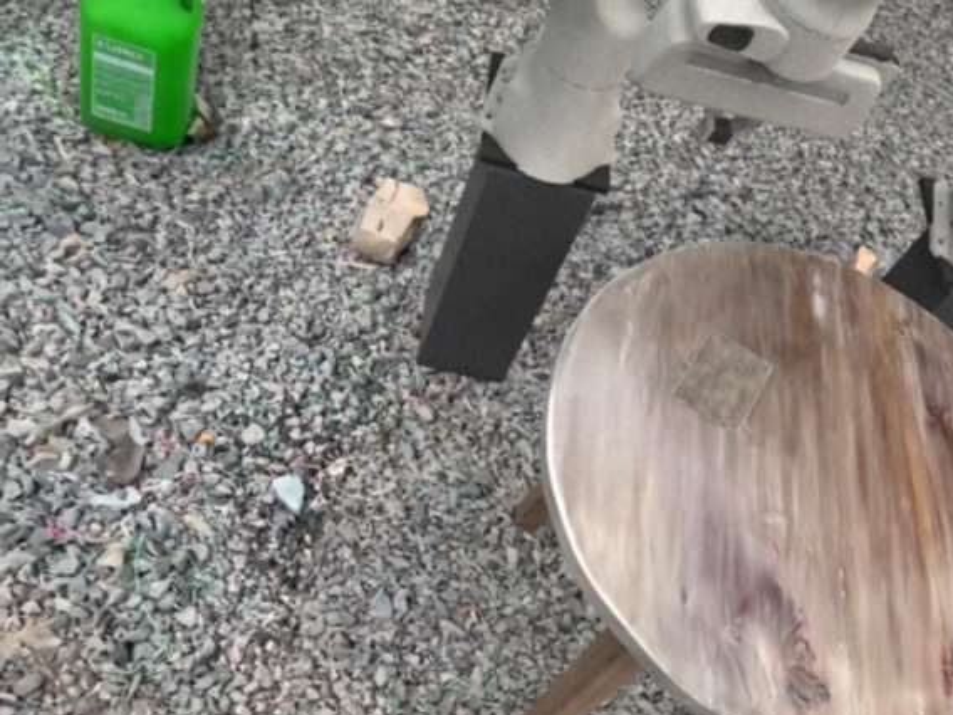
How wide should I open the fingers to get around the beige block at (400, 202)? Tell me briefly.

It's about 0.09 m across.

What's the straight distance from the beige block at (400, 202) over to the round brown wooden table at (801, 589)? Tell me briefly.

Estimated: 1.06 m.

Which one is closer to the lens, the beige block at (400, 202) or the round brown wooden table at (801, 589), in this image? Tell me briefly.

The round brown wooden table is nearer the lens.

